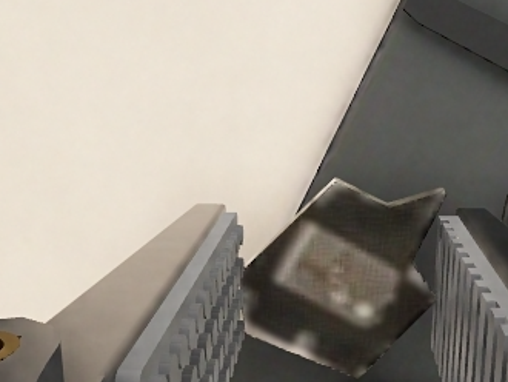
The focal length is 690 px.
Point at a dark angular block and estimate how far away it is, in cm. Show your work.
Location: (324, 296)
Opposite edges: (245, 267), (430, 286)
Span in pixels = √((430 - 245)² + (286 - 267)²) = 186 px
Physical span ≈ 2.9 cm
Distance from the camera = focal length × physical span / span in pixels = 690 × 2.9 / 186 = 10.8 cm
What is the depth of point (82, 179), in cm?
15.1
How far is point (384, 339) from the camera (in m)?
0.11
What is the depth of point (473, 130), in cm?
14.2
